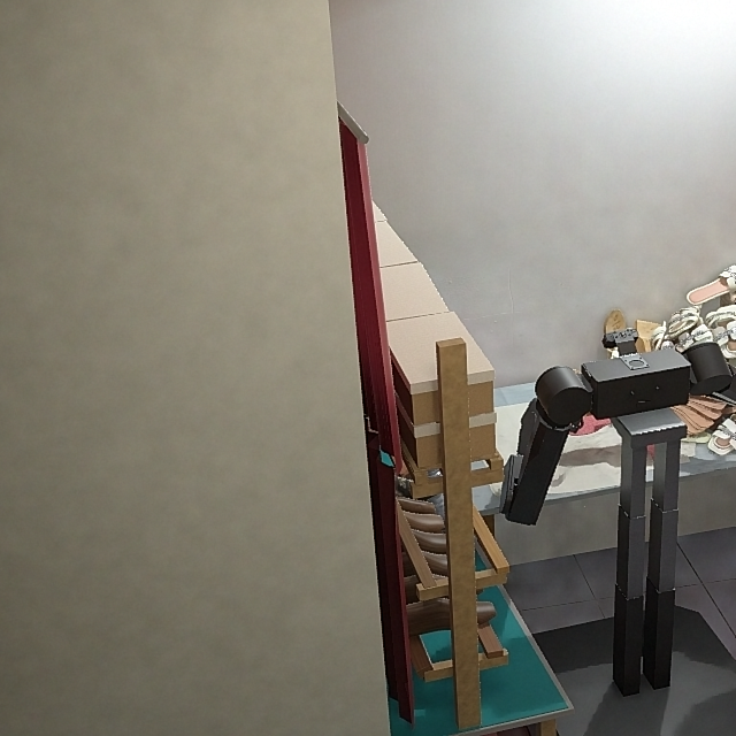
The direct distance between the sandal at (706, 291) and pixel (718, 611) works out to 1.1 metres.
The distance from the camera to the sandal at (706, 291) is 4.2 metres.
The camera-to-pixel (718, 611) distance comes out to 4.3 metres.
